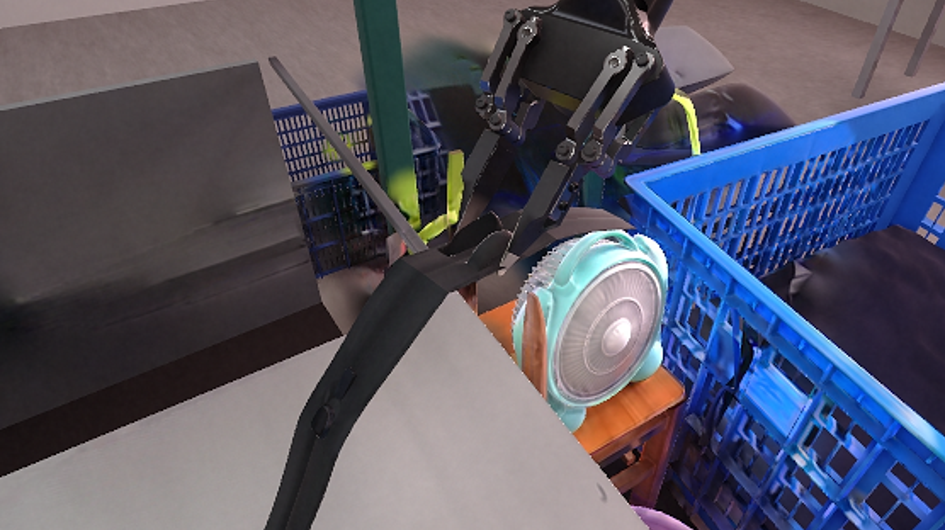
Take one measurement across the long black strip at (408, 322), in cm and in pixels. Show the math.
Real span ≈ 18.4 cm
Edge pixels: (266, 522), (486, 214)
Span in the image = sqrt((486 - 266)^2 + (522 - 214)^2) = 379 px
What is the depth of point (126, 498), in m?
0.36
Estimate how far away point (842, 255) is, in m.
1.33
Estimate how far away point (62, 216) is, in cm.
83.0
